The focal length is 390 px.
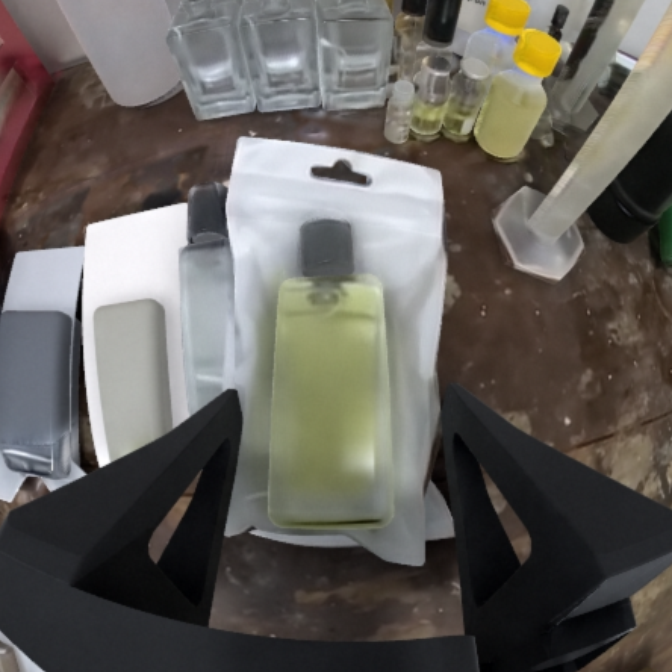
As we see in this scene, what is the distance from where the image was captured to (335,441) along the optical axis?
11.2 centimetres

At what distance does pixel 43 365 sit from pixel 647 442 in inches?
11.32

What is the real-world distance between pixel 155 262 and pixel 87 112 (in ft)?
0.494

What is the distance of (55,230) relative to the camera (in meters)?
0.178

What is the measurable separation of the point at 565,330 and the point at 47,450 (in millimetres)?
238

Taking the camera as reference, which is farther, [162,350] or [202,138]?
[202,138]

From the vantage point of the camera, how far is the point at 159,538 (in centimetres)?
14.6

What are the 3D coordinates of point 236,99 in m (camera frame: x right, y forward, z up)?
(-0.054, 0.178, 0.126)

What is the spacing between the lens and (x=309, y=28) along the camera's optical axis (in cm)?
13.7

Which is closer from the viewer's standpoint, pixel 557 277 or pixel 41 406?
pixel 41 406

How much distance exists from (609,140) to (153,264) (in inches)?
7.45

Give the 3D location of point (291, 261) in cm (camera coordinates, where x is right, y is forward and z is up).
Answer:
(-1.6, 13.4, 2.6)

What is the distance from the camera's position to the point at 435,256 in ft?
0.465

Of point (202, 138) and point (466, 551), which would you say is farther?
point (202, 138)

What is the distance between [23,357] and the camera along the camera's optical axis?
14.1cm

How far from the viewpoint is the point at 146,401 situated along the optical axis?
0.138 meters

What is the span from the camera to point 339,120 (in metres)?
0.189
